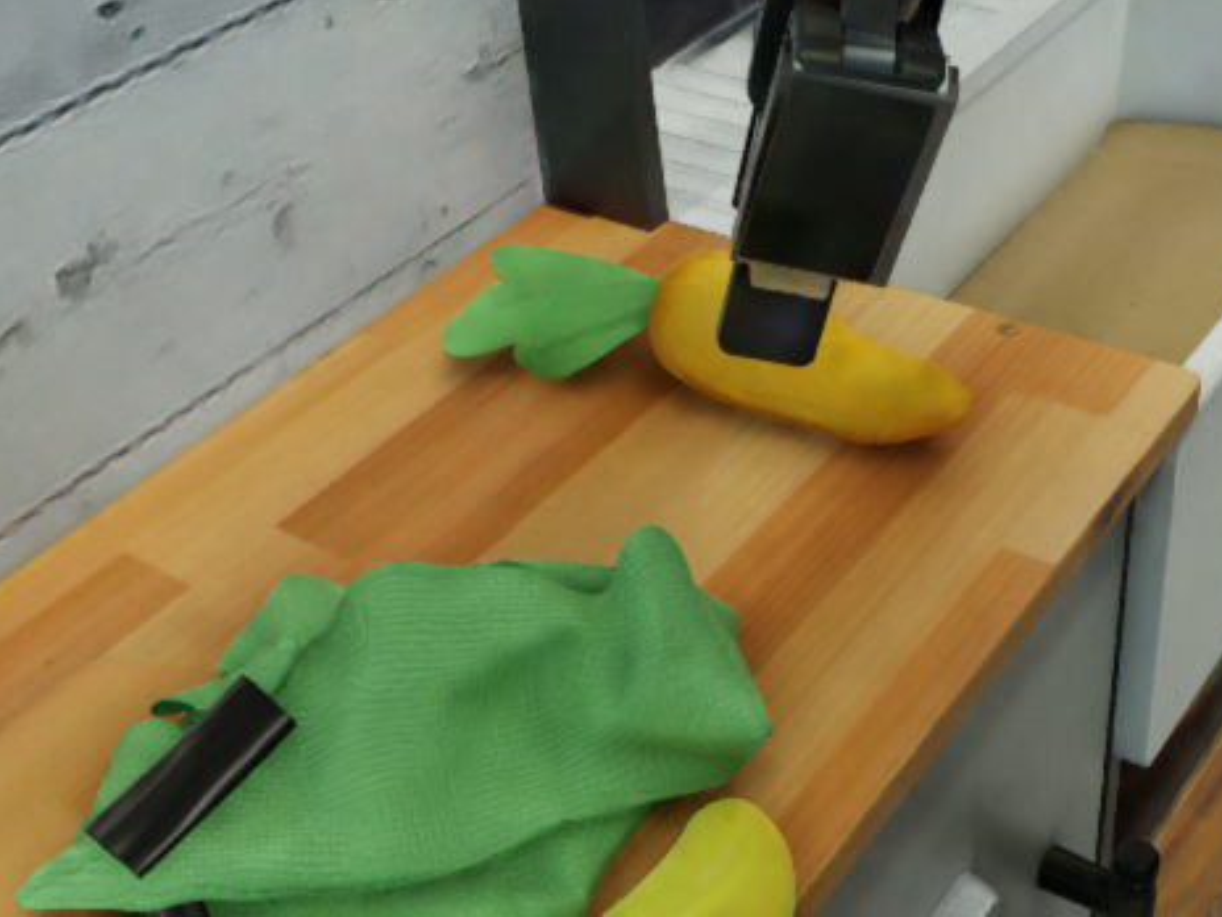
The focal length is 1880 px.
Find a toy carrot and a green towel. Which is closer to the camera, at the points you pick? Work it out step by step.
Toy carrot: pixel (588, 306), depth ≈ 57.8 cm
Green towel: pixel (409, 794), depth ≈ 41.6 cm
Compare the depths: 41.6 < 57.8
Closer: green towel
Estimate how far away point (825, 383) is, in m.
0.54
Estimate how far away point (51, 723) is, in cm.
47.5
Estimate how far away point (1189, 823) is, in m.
0.76
